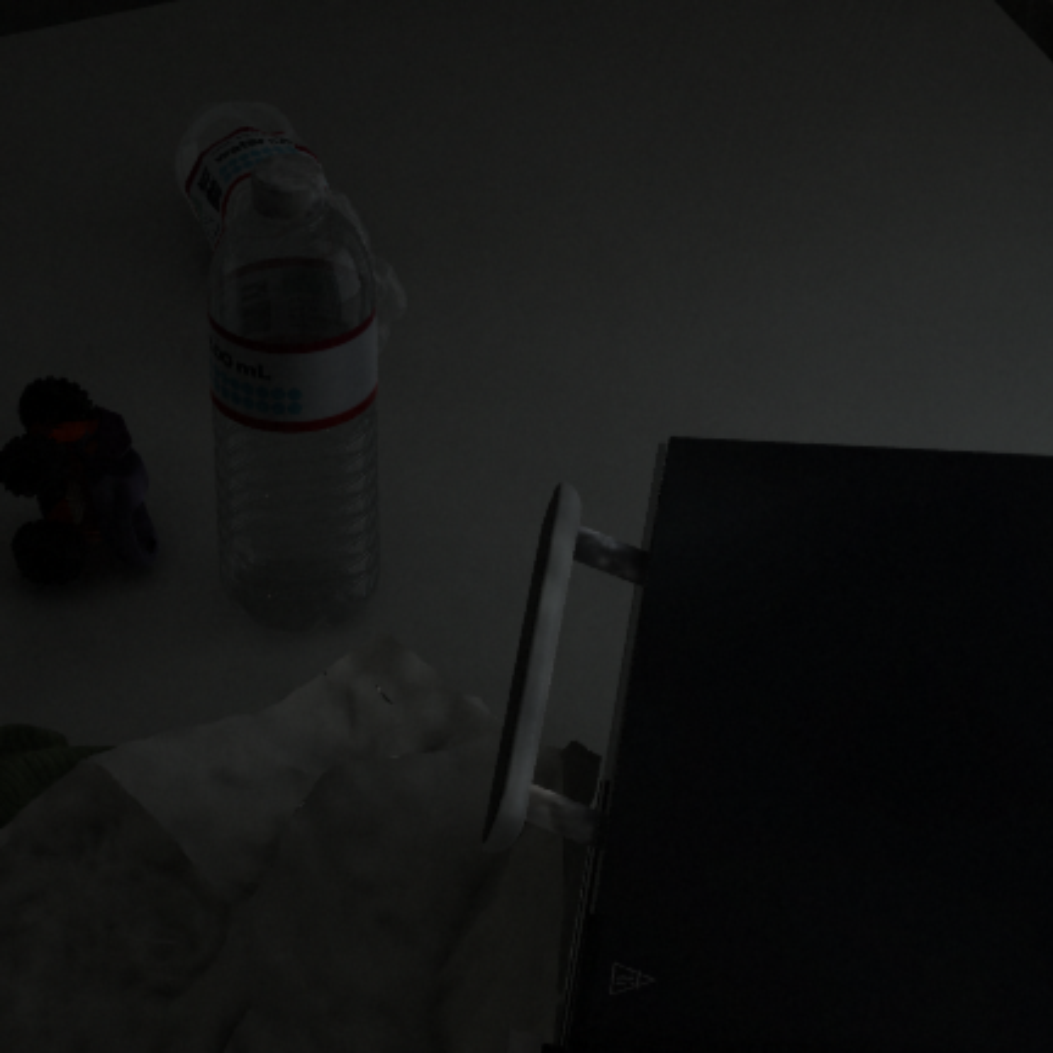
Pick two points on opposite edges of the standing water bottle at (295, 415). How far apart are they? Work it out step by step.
Real size ≈ 6.3 cm
Opposite edges: (212, 420), (377, 412)
Size in the image = √((377 − 212)² + (420 − 412)²) = 165 px
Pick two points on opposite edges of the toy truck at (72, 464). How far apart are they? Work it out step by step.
Real size ≈ 7.1 cm
Opposite edges: (58, 377), (87, 557)
Size in the image = √((87 − 58)² + (557 − 377)²) = 182 px
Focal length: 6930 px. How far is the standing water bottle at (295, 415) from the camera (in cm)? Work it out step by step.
Depth = focal length × real size / size in the image = 6930 × 6.3 / 165 = 264.6 cm
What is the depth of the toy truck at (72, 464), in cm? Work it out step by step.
Depth = focal length × real size / size in the image = 6930 × 7.1 / 182 = 270.3 cm
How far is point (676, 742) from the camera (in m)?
2.29
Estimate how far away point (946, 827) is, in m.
2.26
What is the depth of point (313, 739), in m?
2.55
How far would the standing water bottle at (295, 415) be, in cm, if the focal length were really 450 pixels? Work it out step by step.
Depth = focal length × real size / size in the image = 450 × 6.3 / 165 = 17.2 cm
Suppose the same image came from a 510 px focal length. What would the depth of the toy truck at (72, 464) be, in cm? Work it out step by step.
Depth = focal length × real size / size in the image = 510 × 7.1 / 182 = 19.9 cm
